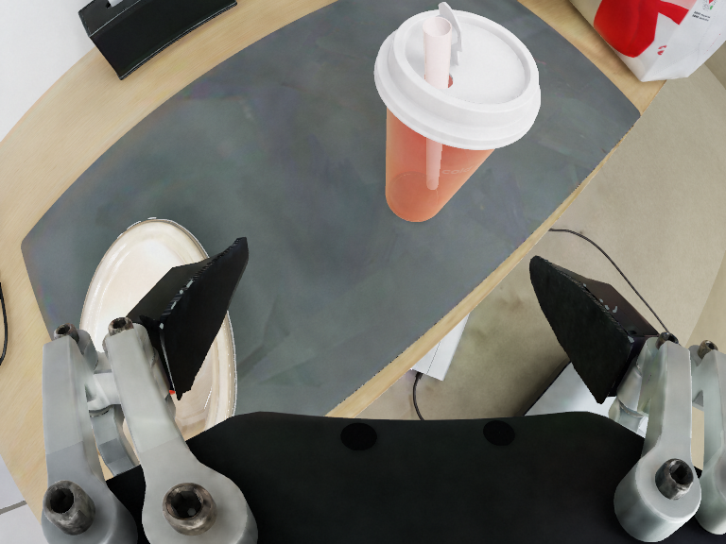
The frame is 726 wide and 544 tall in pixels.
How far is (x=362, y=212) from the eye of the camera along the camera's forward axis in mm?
334

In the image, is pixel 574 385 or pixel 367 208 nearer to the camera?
pixel 367 208

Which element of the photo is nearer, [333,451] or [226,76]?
[333,451]

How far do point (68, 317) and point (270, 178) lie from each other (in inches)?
11.12

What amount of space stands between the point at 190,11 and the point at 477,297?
516 mm

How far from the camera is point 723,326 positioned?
3.465 feet

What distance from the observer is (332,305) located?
12.44 inches

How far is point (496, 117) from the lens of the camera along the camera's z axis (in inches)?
5.77

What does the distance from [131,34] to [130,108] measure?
105 millimetres

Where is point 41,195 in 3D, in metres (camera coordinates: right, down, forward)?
(-0.435, -0.103, 0.339)

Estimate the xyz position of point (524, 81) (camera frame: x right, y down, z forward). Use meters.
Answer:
(0.082, -0.097, 0.153)

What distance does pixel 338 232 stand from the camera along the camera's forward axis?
330 millimetres

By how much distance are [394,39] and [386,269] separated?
0.206 metres

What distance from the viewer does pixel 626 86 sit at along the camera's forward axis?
1.281 ft

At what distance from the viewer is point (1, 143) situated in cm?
36.1

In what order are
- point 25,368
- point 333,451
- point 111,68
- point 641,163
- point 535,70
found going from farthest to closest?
1. point 641,163
2. point 111,68
3. point 25,368
4. point 535,70
5. point 333,451

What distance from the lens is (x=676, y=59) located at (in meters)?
0.338

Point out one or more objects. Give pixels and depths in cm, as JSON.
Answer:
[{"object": "drinking straw", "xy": [438, 38], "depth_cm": 11.2}, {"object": "cup lid", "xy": [471, 110], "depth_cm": 14.3}]
